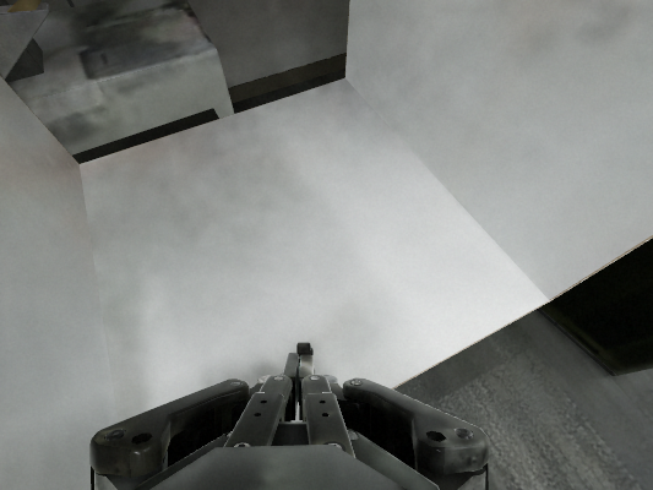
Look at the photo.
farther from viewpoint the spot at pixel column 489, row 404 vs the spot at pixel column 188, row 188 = the spot at pixel column 489, row 404
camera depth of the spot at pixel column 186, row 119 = 359 mm
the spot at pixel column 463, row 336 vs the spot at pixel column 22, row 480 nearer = the spot at pixel column 22, row 480
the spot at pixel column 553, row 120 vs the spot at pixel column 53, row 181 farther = the spot at pixel column 53, row 181
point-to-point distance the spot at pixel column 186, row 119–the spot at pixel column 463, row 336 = 346 mm
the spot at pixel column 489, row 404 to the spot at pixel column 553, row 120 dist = 686 mm
